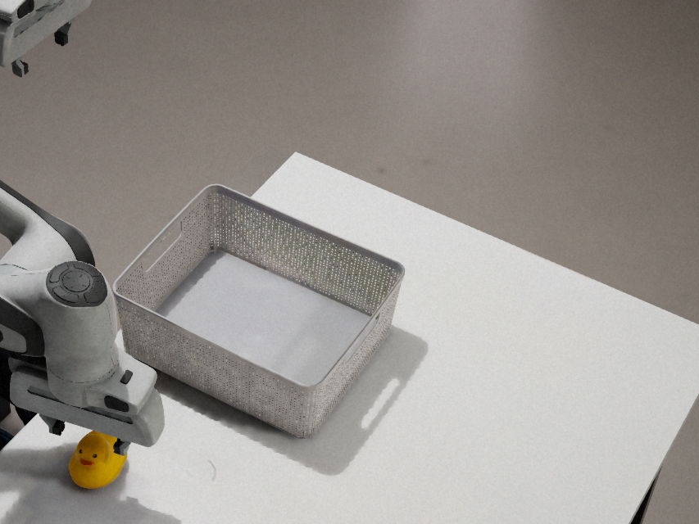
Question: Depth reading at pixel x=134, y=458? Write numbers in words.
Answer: six feet

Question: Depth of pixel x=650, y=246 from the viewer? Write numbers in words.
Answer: eleven feet

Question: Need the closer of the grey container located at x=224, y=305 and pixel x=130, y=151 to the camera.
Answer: the grey container located at x=224, y=305

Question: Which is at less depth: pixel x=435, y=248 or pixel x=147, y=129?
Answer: pixel x=435, y=248

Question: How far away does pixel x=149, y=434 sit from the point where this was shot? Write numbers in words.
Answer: six feet

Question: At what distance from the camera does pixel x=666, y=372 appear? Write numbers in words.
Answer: seven feet

